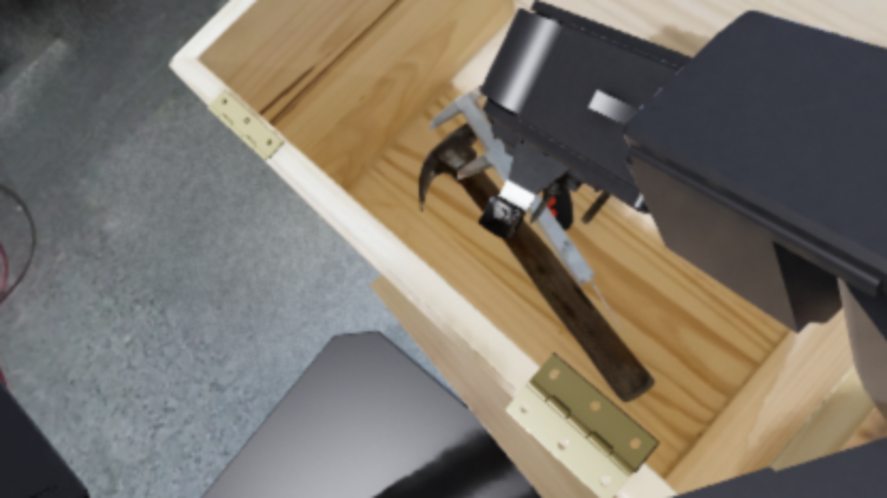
**With the gripper opened to 0.052 m, will the brass hinge at (584, 428) fit between the fingers?**
yep

